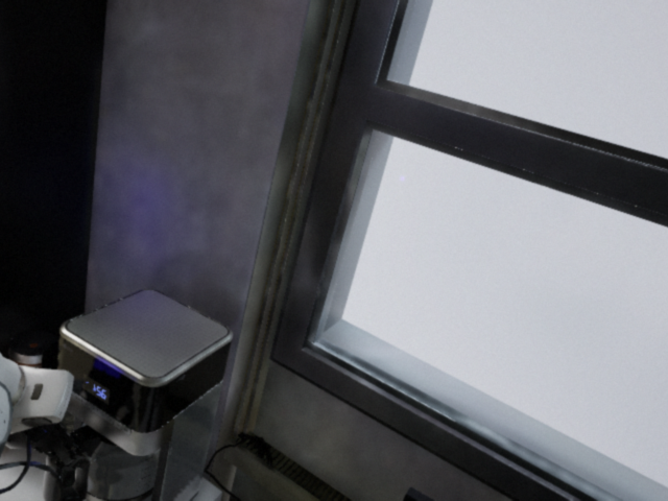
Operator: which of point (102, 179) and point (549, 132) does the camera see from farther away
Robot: Point (102, 179).
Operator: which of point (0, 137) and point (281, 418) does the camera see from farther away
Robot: Point (281, 418).
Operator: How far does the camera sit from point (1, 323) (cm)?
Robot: Around 100.3 cm.
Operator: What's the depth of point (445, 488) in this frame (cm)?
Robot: Around 95.2 cm.
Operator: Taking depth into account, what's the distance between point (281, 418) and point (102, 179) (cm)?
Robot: Around 62.7 cm.
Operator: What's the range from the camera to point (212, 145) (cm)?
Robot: Around 89.8 cm.
